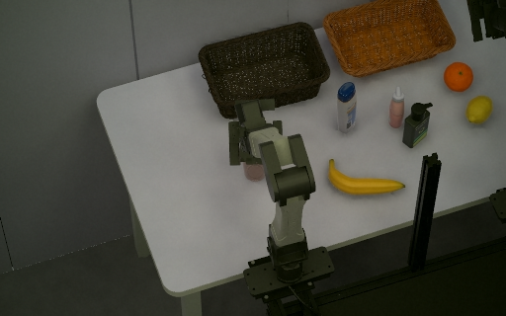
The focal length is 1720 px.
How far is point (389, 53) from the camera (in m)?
4.293
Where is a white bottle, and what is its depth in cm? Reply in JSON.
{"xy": [345, 118], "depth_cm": 410.6}
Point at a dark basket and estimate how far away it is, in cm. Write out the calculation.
Location: (314, 80)
Edge pixels: (208, 84), (323, 55)
Apparent size = √((323 − 208)² + (84 − 55)²) = 119 px
Real size ≈ 29.2 cm
Distance = focal length × real size / apparent size = 1720 × 29.2 / 119 = 422.1 cm
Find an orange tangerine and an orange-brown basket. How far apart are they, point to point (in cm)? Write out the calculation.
Orange tangerine: at (463, 79), depth ≈ 419.1 cm
Orange-brown basket: at (383, 22), depth ≈ 433.2 cm
Offset in the image plane ≈ 23.8 cm
Depth offset = 433.2 − 419.1 = 14.1 cm
Distance = √(offset in the image plane² + depth offset²) = √(23.8² + 14.1²) = 27.7 cm
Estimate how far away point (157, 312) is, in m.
4.736
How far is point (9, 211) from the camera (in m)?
4.557
